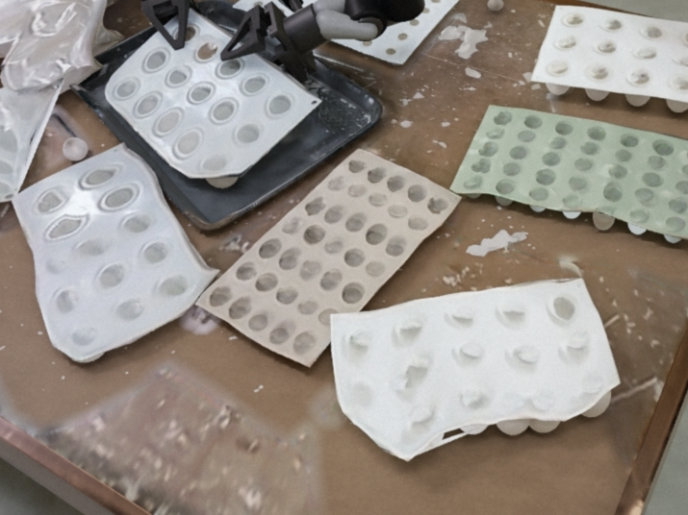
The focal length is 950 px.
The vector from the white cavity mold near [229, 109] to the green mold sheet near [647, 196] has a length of 22.2 inches.
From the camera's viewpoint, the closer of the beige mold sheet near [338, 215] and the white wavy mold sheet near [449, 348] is the white wavy mold sheet.
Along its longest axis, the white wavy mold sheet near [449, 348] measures 11.5 inches.
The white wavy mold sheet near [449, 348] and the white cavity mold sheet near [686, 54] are 23.5 inches apart.
